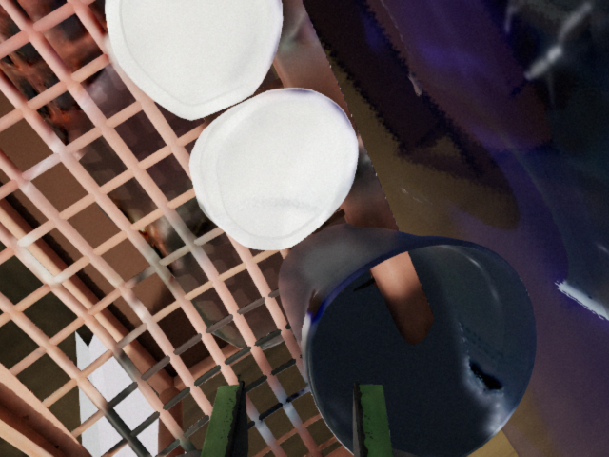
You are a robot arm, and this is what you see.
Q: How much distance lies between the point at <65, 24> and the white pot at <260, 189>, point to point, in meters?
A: 0.106 m.
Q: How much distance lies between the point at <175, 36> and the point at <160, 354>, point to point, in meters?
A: 0.297 m.
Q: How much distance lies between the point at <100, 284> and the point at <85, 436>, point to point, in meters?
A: 0.110 m.
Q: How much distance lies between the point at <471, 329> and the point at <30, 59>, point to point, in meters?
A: 0.219 m.
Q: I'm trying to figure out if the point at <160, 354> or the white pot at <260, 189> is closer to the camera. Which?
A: The white pot at <260, 189>.
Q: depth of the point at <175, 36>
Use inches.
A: 6.3 in.
